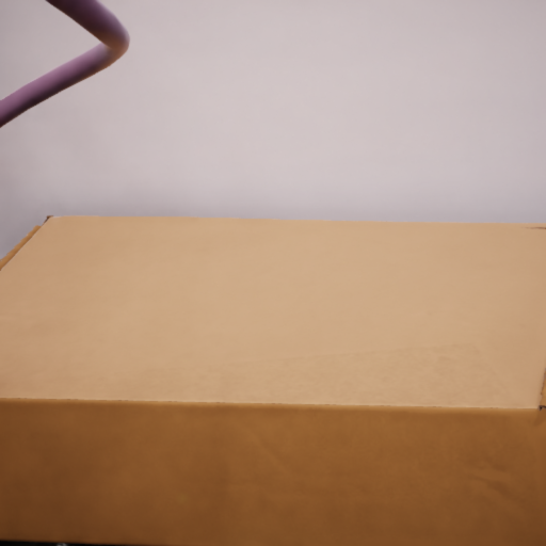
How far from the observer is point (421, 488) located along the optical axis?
1.949ft

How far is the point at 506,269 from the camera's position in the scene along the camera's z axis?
69.3 centimetres

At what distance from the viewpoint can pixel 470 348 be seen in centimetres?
62.3

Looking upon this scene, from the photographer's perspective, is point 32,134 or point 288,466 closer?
point 288,466

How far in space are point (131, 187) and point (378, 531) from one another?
0.270 metres

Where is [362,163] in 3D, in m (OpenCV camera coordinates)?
(0.043, -0.052, 0.788)

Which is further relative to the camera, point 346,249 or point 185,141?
point 185,141

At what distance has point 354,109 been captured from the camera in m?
0.778

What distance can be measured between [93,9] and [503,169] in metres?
0.400

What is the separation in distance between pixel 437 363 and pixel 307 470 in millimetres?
63

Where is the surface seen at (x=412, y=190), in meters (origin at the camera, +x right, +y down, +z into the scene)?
(0.067, -0.040, 0.790)

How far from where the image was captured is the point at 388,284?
2.259 ft

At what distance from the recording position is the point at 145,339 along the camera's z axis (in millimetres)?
658

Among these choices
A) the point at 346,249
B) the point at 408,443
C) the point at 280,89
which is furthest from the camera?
the point at 280,89

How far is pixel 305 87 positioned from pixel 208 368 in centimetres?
19.7

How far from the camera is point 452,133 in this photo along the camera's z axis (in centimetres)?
77.5

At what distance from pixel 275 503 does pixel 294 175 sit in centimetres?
22.8

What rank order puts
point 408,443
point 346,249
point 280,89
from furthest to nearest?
point 280,89 → point 346,249 → point 408,443

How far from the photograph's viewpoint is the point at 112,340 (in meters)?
0.660

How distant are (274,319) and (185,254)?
0.088 m

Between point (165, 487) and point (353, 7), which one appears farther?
point (353, 7)

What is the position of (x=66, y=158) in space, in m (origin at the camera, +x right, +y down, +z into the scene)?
(-0.101, -0.056, 0.811)

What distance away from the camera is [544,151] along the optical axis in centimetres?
77.2
